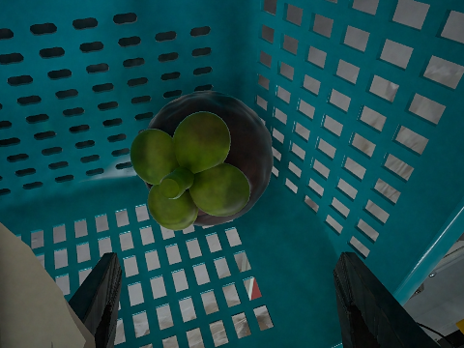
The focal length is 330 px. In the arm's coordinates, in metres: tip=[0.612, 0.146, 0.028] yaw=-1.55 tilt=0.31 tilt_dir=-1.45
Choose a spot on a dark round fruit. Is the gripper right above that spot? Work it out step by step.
Dark round fruit: pixel (203, 147)
Going straight down, the gripper lands at: (208, 213)
Gap right in the picture ≈ 0.000 m
Gap up in the picture ≈ 0.031 m
Picture right, in the arm's axes = (cos(yaw), sin(yaw)) = (cos(-1.55), sin(-1.55)) = (0.021, -1.000)
Picture up, in the arm's axes = (-sin(yaw), cos(yaw)) = (1.000, 0.021)
Move = gap right × picture right + gap up × picture up = 0.000 × (0.021, -1.000) + 0.031 × (1.000, 0.021) = (0.031, 0.001) m
Target = tip + move = (0.612, 0.146) + (0.031, 0.001) = (0.643, 0.147) m
Distance to move = √(0.031² + 0.001²) = 0.031 m
Lined up (within 0.02 m)? 0.031 ≥ 0.02, so no
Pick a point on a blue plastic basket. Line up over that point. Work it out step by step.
Blue plastic basket: pixel (277, 220)
Going straight down, the gripper lands at: (208, 213)
Gap right in the picture ≈ 0.040 m
Gap up in the picture ≈ -0.032 m
Picture right, in the arm's axes = (cos(yaw), sin(yaw)) = (cos(-1.55), sin(-1.55)) = (0.021, -1.000)
Picture up, in the arm's axes = (-sin(yaw), cos(yaw)) = (1.000, 0.021)
Move = gap right × picture right + gap up × picture up = 0.040 × (0.021, -1.000) + (-0.032) × (1.000, 0.021) = (-0.031, -0.041) m
Target = tip + move = (0.612, 0.146) + (-0.031, -0.041) = (0.581, 0.105) m
Distance to move = √((-0.031)² + (-0.041)²) = 0.051 m
Lined up before the move (within 0.02 m)? 0.051 ≥ 0.02, so no
